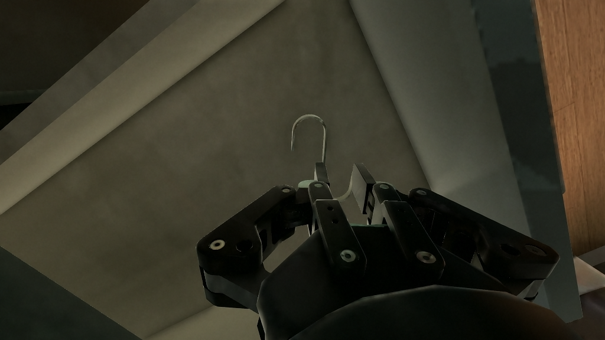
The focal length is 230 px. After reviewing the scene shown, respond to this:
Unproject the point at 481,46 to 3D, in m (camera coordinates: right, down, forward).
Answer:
(0.068, -0.047, 0.085)

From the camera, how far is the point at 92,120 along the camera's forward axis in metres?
0.159

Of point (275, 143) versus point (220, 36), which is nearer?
point (220, 36)

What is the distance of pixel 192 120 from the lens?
0.701 ft

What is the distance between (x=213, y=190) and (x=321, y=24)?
7.49 inches

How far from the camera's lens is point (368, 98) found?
0.687ft

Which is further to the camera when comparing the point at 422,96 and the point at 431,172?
the point at 431,172

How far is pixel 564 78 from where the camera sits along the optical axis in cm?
77.4

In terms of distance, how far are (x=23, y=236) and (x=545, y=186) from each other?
1.545ft

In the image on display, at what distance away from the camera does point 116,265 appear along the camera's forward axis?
0.282 m

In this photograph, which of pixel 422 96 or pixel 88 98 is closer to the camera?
pixel 88 98

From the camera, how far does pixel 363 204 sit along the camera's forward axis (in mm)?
142

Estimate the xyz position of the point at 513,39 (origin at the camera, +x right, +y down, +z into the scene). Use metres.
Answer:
(0.078, -0.049, 0.084)

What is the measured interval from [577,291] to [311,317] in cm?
19.0

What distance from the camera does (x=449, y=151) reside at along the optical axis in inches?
6.26

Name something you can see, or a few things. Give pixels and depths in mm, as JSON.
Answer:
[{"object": "metal hook", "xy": [325, 146], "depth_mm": 160}]

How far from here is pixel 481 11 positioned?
0.262 feet

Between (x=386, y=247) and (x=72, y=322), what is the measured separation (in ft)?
0.553
